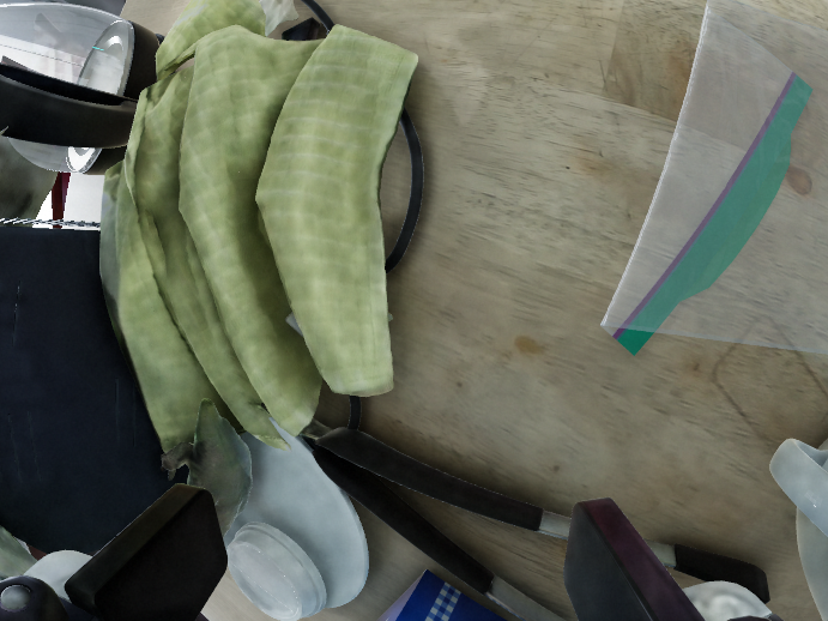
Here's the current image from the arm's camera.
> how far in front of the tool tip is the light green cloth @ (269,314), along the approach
13.3 cm.
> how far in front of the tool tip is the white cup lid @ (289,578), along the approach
13.0 cm.
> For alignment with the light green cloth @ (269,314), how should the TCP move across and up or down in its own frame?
Left by 7.5 cm / up by 2.1 cm.
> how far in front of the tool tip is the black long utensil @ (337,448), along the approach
12.7 cm.
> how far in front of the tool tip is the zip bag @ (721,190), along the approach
7.8 cm.
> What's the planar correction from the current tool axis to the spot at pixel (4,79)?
Left by 25.2 cm / up by 16.6 cm.
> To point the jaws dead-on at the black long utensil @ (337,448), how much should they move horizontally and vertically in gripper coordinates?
Left by 4.0 cm / down by 5.0 cm.
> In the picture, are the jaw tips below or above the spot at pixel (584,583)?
Above.
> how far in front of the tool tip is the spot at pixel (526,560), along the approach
10.9 cm.
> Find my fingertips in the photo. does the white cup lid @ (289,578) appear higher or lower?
Lower.
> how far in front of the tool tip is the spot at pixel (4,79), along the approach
7.1 cm.
